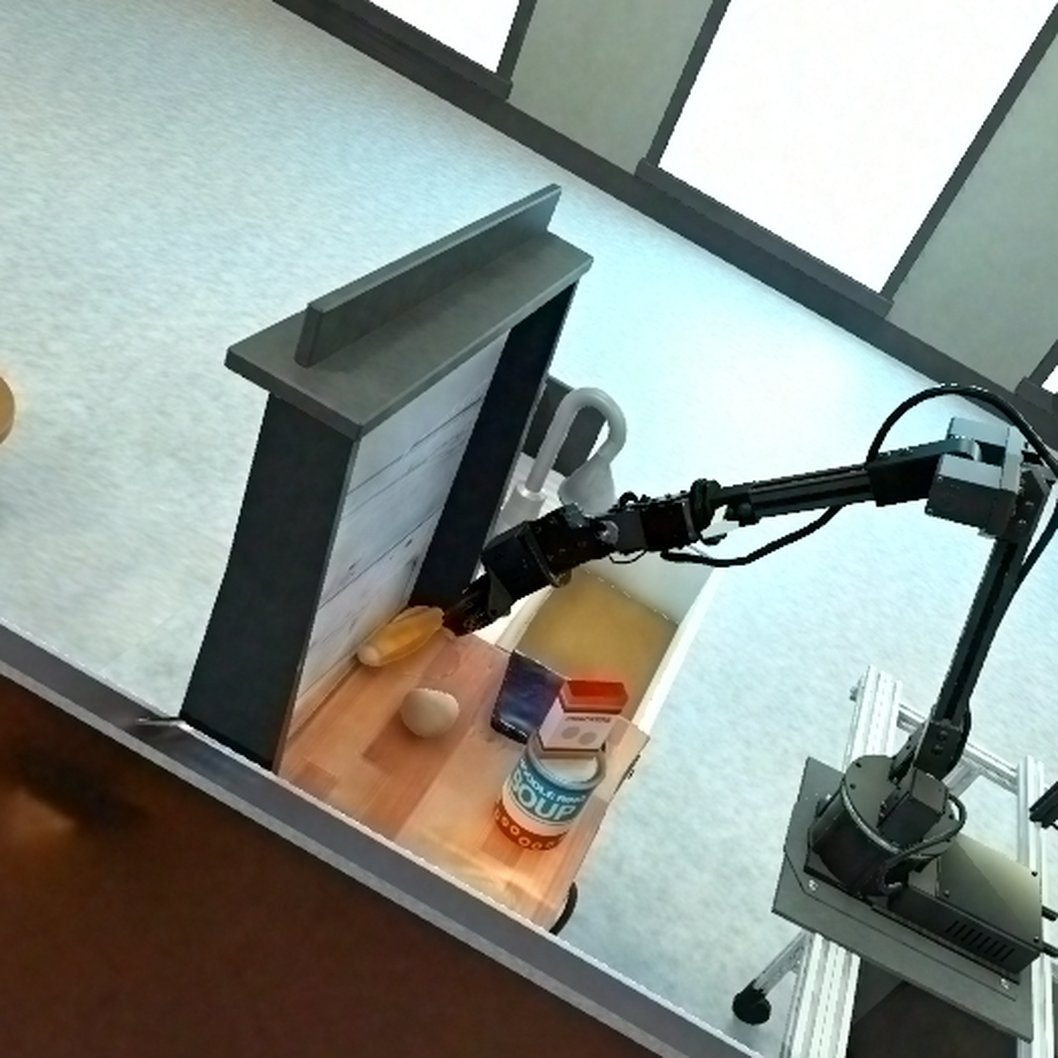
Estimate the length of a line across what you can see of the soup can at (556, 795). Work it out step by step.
True span: about 6.3 cm
Edge pixels: (511, 771), (582, 809)
Span in the image = sqrt((582 - 511)^2 + (809 - 771)^2) = 81 px
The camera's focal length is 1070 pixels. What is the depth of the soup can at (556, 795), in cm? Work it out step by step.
Depth = focal length * true span / span in the image = 1070 * 6.3 / 81 = 83.2 cm
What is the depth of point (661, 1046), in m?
0.56
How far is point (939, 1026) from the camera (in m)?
1.10
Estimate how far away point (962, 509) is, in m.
0.66
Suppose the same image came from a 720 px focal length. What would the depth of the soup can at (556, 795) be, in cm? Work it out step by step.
Depth = focal length * true span / span in the image = 720 * 6.3 / 81 = 56.0 cm
